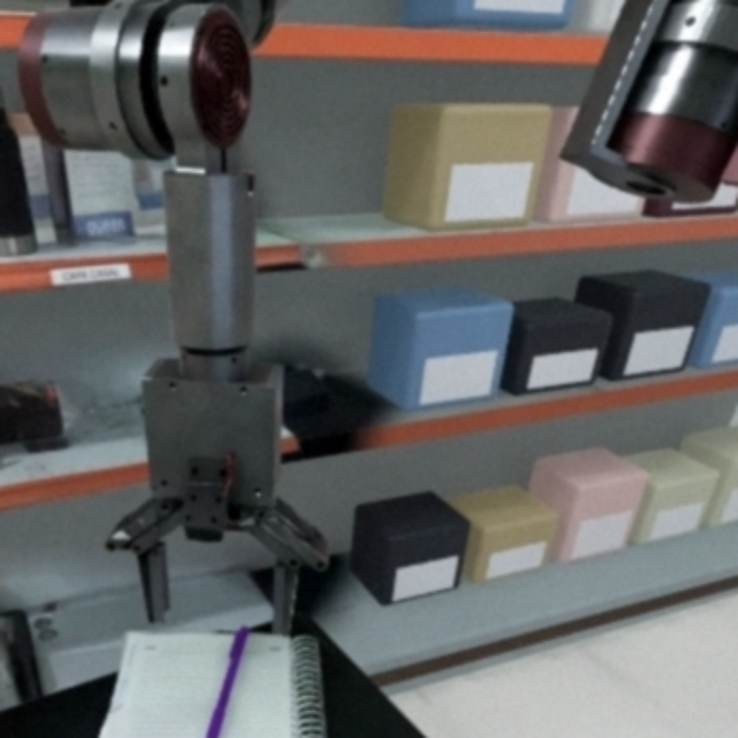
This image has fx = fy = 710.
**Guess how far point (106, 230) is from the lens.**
Depth: 46.1 inches.

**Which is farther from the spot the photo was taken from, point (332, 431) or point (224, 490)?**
Point (332, 431).

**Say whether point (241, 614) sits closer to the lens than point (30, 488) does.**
No

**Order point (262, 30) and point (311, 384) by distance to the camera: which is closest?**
Closer: point (262, 30)

